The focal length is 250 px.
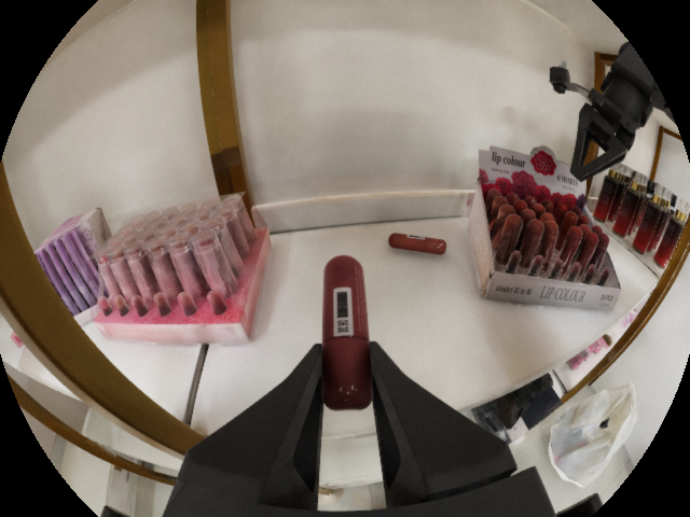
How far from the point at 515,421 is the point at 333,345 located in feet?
2.157

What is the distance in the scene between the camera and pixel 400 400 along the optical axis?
5.5cm

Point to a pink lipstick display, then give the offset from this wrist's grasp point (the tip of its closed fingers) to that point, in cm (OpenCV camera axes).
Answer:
(136, 298), offset (-20.9, -0.2, 7.7)

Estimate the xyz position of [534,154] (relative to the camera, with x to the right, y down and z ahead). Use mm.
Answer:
(300, -165, 285)

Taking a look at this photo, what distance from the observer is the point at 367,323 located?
109mm

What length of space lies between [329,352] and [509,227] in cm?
24.6

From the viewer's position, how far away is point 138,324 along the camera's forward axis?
185mm

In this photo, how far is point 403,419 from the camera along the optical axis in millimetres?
47

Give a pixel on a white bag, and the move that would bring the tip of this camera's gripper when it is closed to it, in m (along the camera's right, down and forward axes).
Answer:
(562, 431), offset (1.018, 0.769, 0.515)

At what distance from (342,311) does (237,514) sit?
0.288ft

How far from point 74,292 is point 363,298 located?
40.5 cm

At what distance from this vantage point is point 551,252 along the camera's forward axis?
0.228 meters

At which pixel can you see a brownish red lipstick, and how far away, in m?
(514,224), 0.227 m

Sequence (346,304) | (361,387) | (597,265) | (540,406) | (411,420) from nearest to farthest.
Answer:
(411,420) < (361,387) < (346,304) < (597,265) < (540,406)

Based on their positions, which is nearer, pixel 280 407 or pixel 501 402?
pixel 280 407

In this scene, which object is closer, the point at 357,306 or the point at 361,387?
the point at 361,387

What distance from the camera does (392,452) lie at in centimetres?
7.0

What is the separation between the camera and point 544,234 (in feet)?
0.743

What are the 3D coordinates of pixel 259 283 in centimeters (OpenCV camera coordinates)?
(-9.8, 2.9, 26.9)

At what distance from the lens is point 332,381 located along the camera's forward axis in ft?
0.287

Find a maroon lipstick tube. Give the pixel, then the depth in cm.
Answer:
[340,335], 9.9 cm
